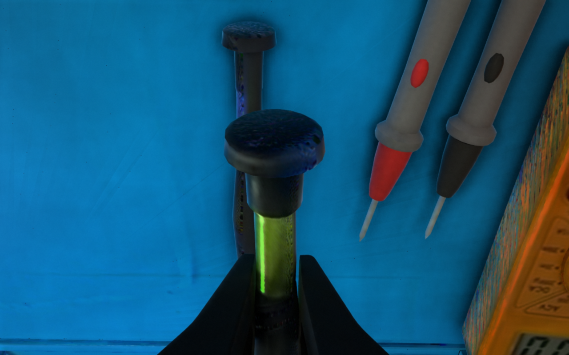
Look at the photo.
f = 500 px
Only counting the approach direction, the red-tipped multimeter probe at (438,37) is forward of the fingertip plane by 37 mm.
For alignment with the black-tipped multimeter probe at (520,24), the direction of travel is right.
Depth-wise, along the approach, the black-tipped multimeter probe at (520,24) lies in front of the fingers by 37 mm.
Taken left-right from the claw, the red-tipped multimeter probe at (438,37) is located 40 mm to the right.
